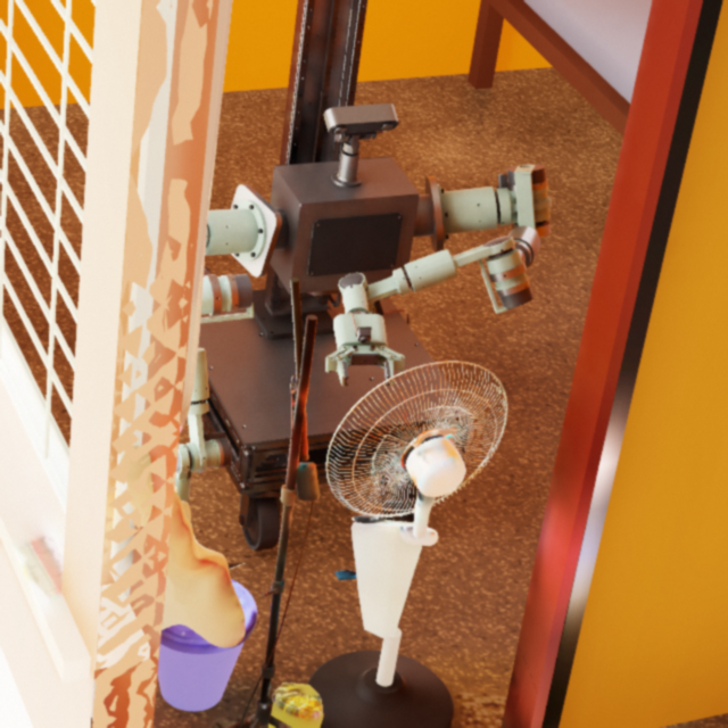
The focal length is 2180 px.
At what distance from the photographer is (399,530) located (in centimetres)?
424.3

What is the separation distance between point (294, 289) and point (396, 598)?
0.826m

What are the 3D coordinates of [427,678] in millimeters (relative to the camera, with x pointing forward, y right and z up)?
(4568, 132, -658)

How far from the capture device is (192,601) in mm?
3973

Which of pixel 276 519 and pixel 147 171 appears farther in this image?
pixel 276 519

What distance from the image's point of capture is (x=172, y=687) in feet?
14.475

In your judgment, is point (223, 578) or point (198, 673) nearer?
point (223, 578)

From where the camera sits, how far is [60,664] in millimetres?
3879

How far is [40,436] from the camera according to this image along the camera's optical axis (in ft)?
14.333

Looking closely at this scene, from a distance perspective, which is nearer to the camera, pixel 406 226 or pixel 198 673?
pixel 198 673

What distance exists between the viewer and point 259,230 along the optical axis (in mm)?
4550

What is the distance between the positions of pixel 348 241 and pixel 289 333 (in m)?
0.425

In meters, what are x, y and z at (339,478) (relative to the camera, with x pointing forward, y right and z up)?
(4.784, -0.054, -0.250)

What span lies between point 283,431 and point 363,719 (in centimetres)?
65.2

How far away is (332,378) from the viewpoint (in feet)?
16.003

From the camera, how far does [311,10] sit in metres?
4.576

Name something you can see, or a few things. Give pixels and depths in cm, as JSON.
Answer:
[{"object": "black tripod stand", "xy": [296, 471], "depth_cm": 399.8}]

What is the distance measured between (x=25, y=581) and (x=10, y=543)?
0.106 m
